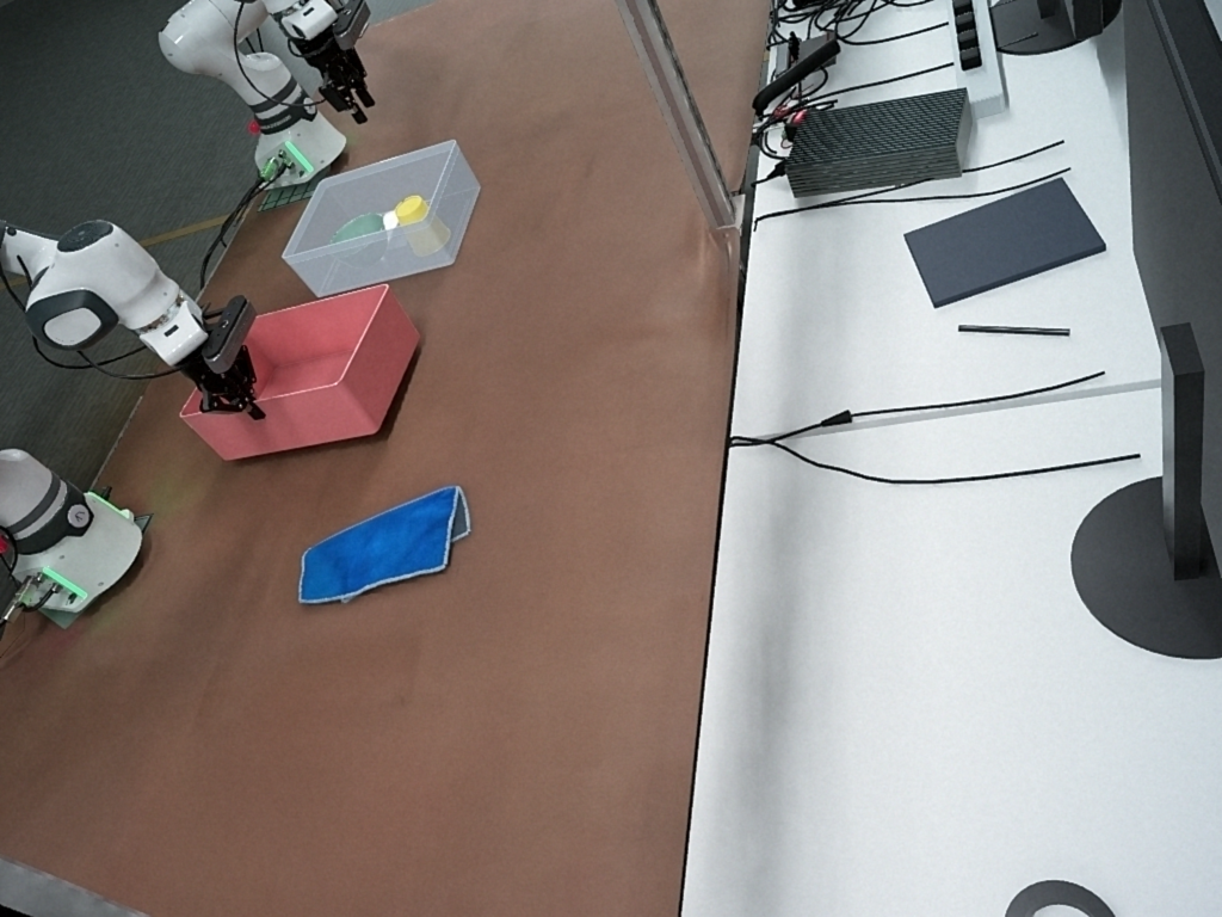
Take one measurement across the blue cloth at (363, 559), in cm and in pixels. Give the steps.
Real span ≈ 26.2 cm
Edges: (299, 585), (469, 517)
Span in the image = √((469 − 299)² + (585 − 517)²) = 183 px
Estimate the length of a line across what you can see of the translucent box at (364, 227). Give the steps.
Real span ≈ 37.6 cm
Edges: (282, 253), (478, 193)
Span in the image = √((478 − 282)² + (253 − 193)²) = 205 px
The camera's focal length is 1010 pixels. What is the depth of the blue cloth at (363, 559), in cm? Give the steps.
Depth = focal length × real span ÷ span in the image = 1010 × 26.2 ÷ 183 = 144.6 cm
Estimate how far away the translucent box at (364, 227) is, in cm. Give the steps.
Depth = focal length × real span ÷ span in the image = 1010 × 37.6 ÷ 205 = 185.2 cm
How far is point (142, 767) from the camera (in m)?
1.329
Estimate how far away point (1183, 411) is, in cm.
76.5
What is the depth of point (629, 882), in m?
0.972
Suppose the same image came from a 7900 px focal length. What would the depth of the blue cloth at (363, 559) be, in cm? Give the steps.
Depth = focal length × real span ÷ span in the image = 7900 × 26.2 ÷ 183 = 1131.0 cm
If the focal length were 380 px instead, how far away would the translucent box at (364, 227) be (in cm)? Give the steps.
Depth = focal length × real span ÷ span in the image = 380 × 37.6 ÷ 205 = 69.7 cm
